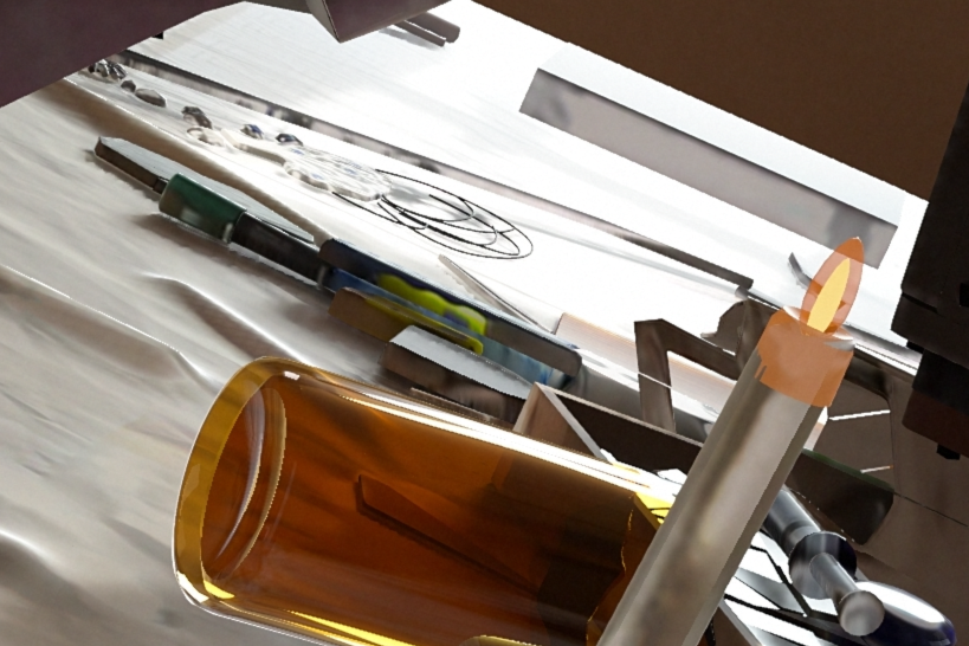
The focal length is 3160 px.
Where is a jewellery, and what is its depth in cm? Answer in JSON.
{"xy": [355, 178], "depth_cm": 153.2}
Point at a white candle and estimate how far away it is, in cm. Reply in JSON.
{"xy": [756, 409], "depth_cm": 81.3}
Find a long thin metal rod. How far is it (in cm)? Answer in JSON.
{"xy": [196, 79], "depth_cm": 151.8}
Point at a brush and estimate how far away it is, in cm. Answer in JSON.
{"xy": [440, 361], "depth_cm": 122.1}
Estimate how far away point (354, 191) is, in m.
1.502
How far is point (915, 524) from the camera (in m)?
1.188
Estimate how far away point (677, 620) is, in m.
0.827
